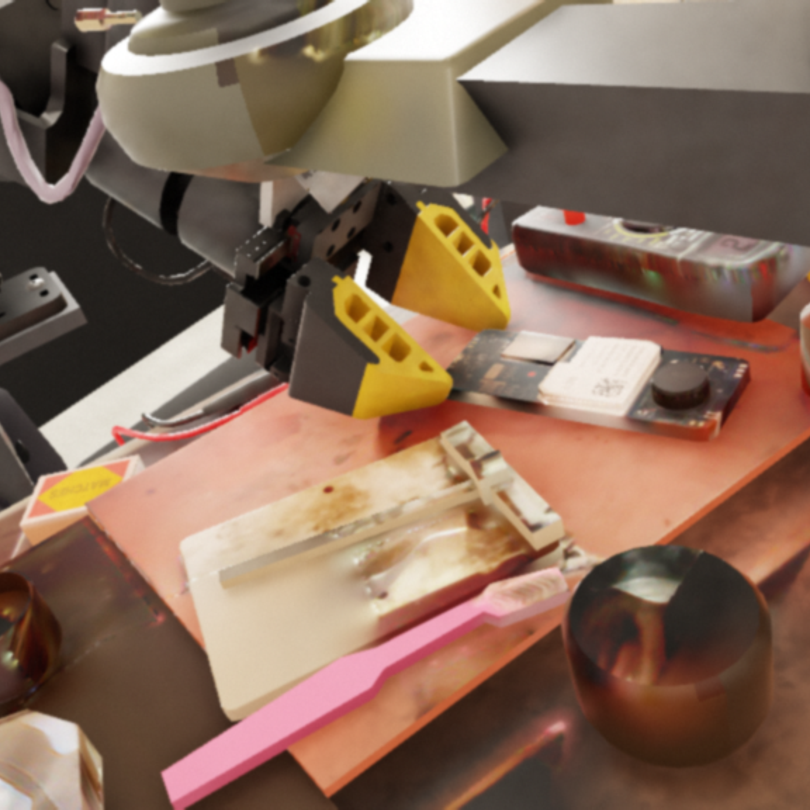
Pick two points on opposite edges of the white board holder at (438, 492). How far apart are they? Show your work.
Physical size ≈ 12.2 cm
Edge pixels: (202, 634), (520, 476)
Size in pixels = √((520 - 202)² + (634 - 476)²) = 355 px
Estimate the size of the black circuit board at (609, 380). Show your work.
Physical size ≈ 12.0 cm
Edge pixels: (458, 354), (736, 402)
Size in pixels = √((736 - 458)² + (402 - 354)²) = 282 px
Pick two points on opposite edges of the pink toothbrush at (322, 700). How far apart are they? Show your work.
Physical size ≈ 13.6 cm
Edge pixels: (166, 785), (559, 572)
Size in pixels = √((559 - 166)² + (785 - 572)²) = 447 px
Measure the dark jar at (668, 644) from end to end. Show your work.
Physical size ≈ 6.3 cm
Edge pixels: (657, 544), (682, 767)
Size in pixels = √((682 - 657)² + (767 - 544)²) = 224 px
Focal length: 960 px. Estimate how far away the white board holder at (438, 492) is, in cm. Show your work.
Distance = focal length · physical size / size in pixels = 960 · 12.2 / 355 = 33.0 cm
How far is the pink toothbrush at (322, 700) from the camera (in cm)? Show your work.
Distance = focal length · physical size / size in pixels = 960 · 13.6 / 447 = 29.2 cm
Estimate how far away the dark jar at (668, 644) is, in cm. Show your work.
Distance = focal length · physical size / size in pixels = 960 · 6.3 / 224 = 27.0 cm
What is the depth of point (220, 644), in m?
0.320
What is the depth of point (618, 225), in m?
0.431
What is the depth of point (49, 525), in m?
0.431
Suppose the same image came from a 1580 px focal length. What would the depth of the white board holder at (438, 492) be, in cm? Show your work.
Distance = focal length · physical size / size in pixels = 1580 · 12.2 / 355 = 54.3 cm
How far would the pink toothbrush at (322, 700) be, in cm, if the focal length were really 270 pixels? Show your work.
Distance = focal length · physical size / size in pixels = 270 · 13.6 / 447 = 8.2 cm
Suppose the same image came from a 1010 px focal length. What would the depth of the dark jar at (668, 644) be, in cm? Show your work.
Distance = focal length · physical size / size in pixels = 1010 · 6.3 / 224 = 28.4 cm
